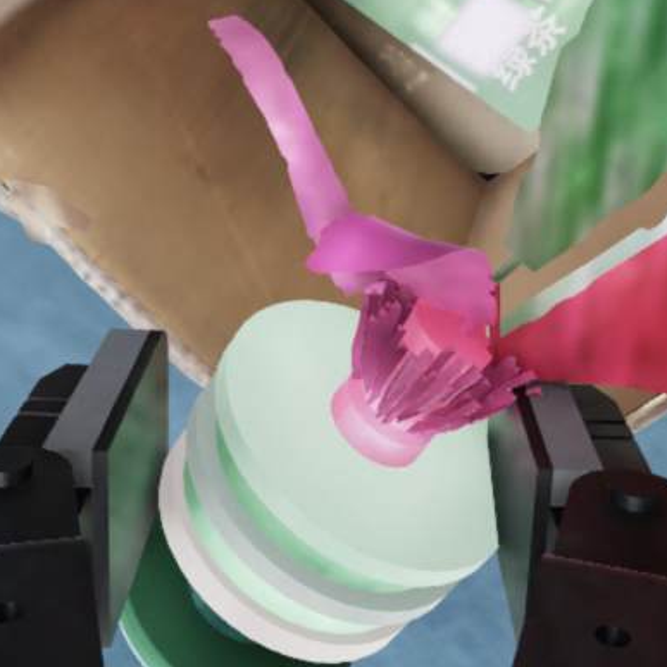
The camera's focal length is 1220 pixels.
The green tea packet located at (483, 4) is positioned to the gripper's right.
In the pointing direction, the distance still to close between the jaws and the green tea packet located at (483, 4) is 207 millimetres.
